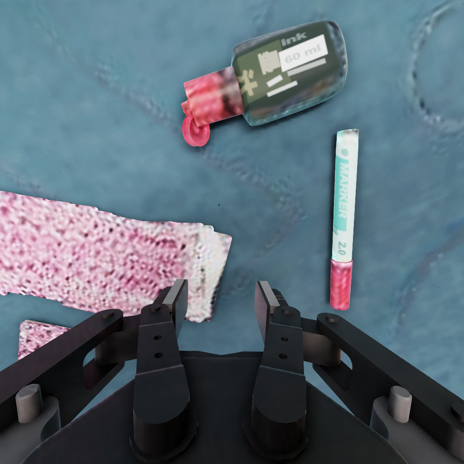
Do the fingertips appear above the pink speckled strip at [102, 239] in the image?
No.
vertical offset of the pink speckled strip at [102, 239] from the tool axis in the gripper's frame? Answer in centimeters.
up 3
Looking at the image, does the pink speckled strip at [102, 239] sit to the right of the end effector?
No.
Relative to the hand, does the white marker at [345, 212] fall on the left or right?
right
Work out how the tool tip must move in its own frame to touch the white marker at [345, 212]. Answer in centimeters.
right 10, then up 5, then forward 4
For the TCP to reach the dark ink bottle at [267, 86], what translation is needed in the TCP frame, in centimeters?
right 3, then up 13, then forward 2
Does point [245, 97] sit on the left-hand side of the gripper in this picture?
No.
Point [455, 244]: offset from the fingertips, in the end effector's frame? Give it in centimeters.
right 21, then up 2, then forward 6
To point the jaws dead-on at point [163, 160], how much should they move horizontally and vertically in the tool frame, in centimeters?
left 5, then up 9
